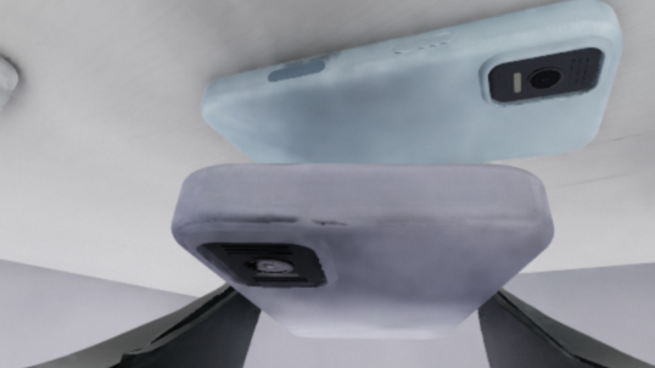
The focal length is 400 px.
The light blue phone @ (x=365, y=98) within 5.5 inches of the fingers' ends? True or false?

True.

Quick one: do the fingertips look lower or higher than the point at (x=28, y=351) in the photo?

Higher.

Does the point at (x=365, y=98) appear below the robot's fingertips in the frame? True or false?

False.

